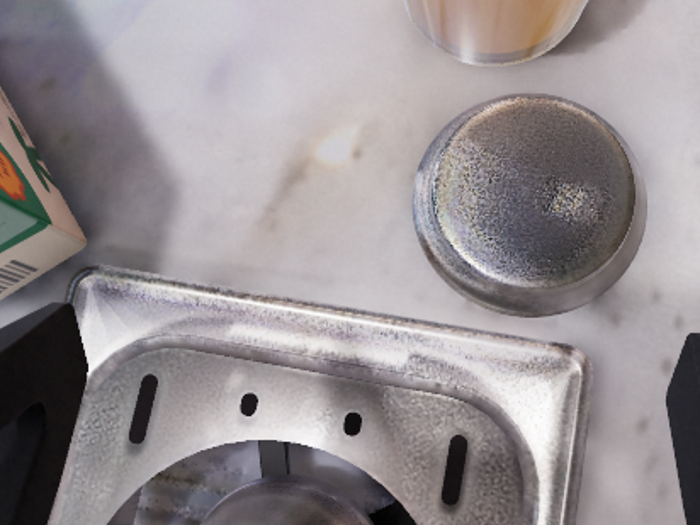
Guess how far the round steel lid located at (x=513, y=235) is from the lens. Report lengths in millimeters. Answer: 220 mm
Need depth of the spot at (x=384, y=277) from the camera. Report lengths in millimeters. Answer: 236 mm
What is the depth value of the spot at (x=206, y=70), in millimeters? Answer: 258 mm
I want to know how far the spot at (x=677, y=116) is from the round steel lid located at (x=513, y=235). Report lengths in millimeters. Answer: 68 mm
From the viewpoint of this shot, is the spot at (x=252, y=7) under 600 mm away? Answer: Yes
please estimate depth for the spot at (x=677, y=116)
Report lengths in millimeters. Answer: 236 mm
